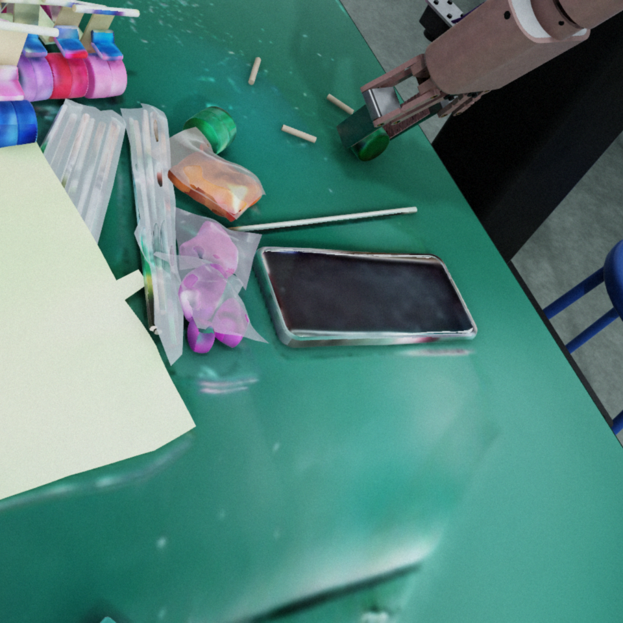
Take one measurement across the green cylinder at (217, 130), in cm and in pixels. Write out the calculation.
Actual span ≈ 3.5 cm
Endpoints: (195, 114), (233, 141)
Span in pixels = √((233 − 195)² + (141 − 114)²) = 47 px
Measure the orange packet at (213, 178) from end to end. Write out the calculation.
Actual span ≈ 7.3 cm
Endpoints: (165, 140), (248, 207)
Span in pixels = √((248 − 165)² + (207 − 140)²) = 107 px
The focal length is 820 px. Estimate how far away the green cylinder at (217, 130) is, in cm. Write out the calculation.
Distance = focal length × actual span ÷ span in pixels = 820 × 3.5 ÷ 47 = 61.1 cm
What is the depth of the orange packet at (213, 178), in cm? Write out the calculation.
Distance = focal length × actual span ÷ span in pixels = 820 × 7.3 ÷ 107 = 55.9 cm
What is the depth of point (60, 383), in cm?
44.5
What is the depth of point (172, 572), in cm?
41.2
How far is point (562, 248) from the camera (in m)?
2.19
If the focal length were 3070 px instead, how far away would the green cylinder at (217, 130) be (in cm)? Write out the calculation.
Distance = focal length × actual span ÷ span in pixels = 3070 × 3.5 ÷ 47 = 228.6 cm
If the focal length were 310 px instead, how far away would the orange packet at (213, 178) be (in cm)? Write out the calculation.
Distance = focal length × actual span ÷ span in pixels = 310 × 7.3 ÷ 107 = 21.1 cm
